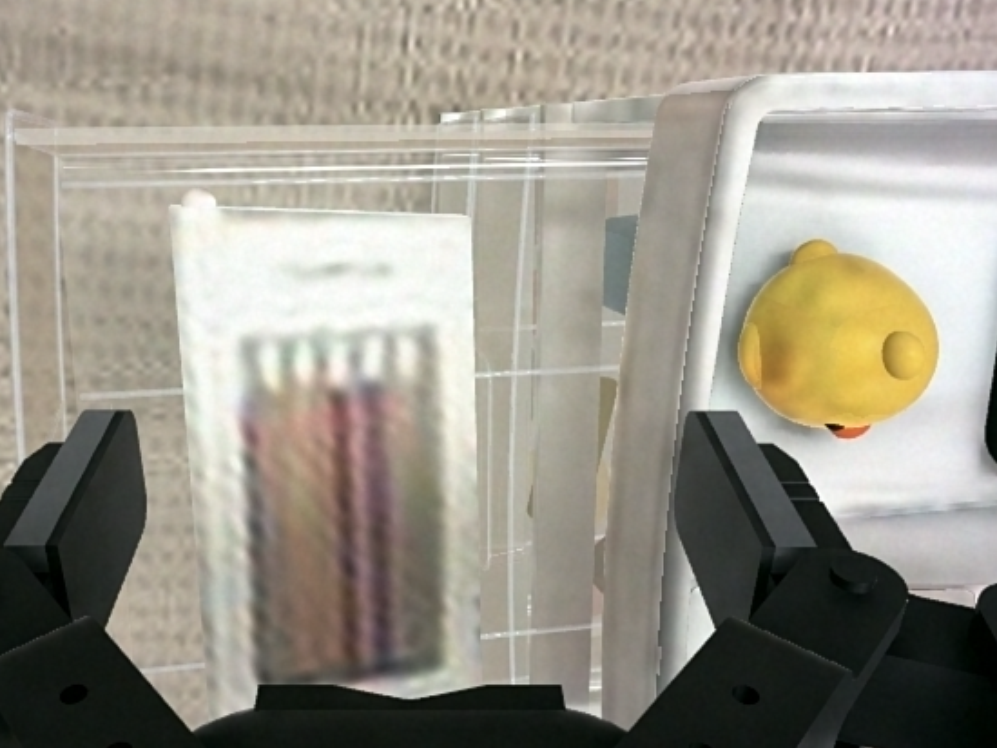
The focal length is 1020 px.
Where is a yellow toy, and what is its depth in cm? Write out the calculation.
Position in the image: (858, 312)
Opposite edges: (767, 283), (908, 405)
Apparent size = √((908 - 767)² + (405 - 283)²) = 186 px
Real size ≈ 3.3 cm
Distance from the camera = focal length × real size / apparent size = 1020 × 3.3 / 186 = 18.1 cm
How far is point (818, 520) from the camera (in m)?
0.135
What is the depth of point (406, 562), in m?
0.258
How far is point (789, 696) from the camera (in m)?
0.093
